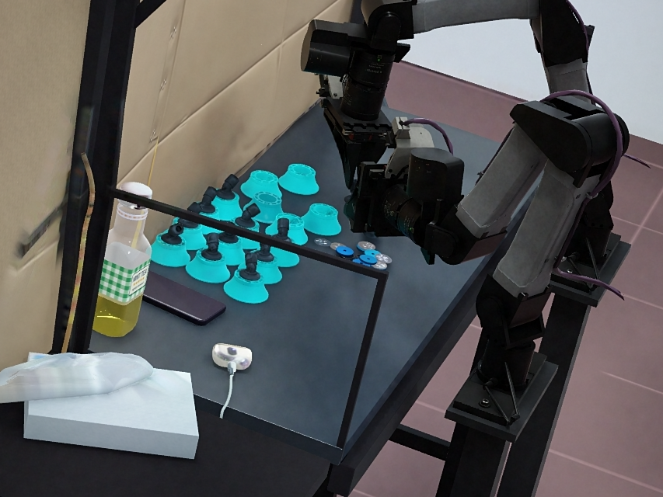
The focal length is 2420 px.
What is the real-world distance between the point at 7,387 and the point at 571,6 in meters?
1.054

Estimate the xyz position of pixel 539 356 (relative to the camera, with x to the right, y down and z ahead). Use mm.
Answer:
(282, 146, 3289)

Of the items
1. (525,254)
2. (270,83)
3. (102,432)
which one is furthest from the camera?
(270,83)

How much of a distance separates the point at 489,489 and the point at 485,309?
26.4 cm

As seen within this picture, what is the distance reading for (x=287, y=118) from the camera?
3.844 metres

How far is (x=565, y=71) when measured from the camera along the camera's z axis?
11.251 feet

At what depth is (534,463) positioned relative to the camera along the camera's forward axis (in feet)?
12.261

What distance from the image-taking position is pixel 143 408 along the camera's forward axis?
9.573 feet

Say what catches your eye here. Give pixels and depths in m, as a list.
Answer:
- white bag [6,384]: 2.859 m
- phone [160,288]: 3.269 m

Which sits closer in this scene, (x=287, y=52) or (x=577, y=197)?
(x=577, y=197)

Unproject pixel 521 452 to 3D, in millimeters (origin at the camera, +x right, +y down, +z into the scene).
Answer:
(294, 315, 3737)

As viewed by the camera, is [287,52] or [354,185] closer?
[354,185]

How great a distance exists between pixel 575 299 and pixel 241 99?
57.6cm

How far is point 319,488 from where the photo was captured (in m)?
3.069

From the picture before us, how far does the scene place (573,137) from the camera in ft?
9.834

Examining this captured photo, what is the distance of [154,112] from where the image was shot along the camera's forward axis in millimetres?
3236

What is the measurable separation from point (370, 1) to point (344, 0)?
570mm

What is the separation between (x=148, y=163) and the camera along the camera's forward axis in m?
3.294
